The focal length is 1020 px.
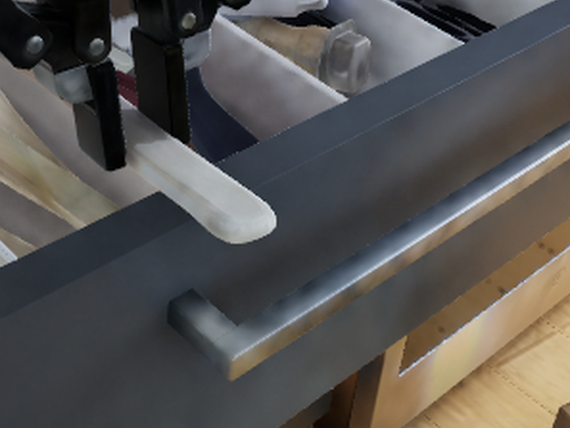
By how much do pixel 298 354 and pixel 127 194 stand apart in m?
0.126

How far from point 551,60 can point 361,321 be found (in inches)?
5.77

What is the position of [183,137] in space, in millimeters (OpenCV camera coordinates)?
(-33, -25, 333)

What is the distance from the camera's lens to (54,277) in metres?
0.307

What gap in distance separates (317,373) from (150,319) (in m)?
0.134

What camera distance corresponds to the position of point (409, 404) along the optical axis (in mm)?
1287

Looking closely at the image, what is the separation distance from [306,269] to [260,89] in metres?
0.173

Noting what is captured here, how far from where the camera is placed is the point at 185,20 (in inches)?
12.19

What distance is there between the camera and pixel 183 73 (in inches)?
12.66

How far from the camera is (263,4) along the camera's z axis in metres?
0.592

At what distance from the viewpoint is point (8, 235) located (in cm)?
47.1

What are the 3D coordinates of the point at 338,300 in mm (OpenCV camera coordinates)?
(19, 30, 359)

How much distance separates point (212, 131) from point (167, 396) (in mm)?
170

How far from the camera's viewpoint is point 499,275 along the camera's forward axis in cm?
127.3

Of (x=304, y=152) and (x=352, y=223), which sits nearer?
(x=304, y=152)

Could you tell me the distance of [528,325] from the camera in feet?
4.802

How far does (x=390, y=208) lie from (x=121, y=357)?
0.136 m

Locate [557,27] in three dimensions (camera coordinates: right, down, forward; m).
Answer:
(0.122, -0.083, 0.450)

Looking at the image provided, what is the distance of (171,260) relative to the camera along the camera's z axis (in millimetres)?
335
